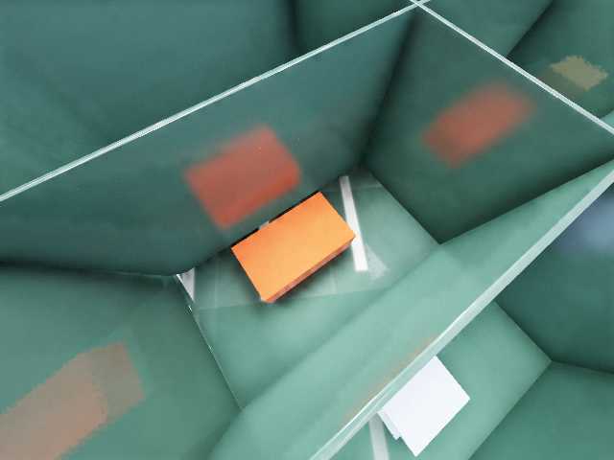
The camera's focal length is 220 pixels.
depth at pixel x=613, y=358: 2.6 in
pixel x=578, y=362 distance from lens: 3.0 in
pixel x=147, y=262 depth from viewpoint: 2.9 in
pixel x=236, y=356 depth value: 3.4 in
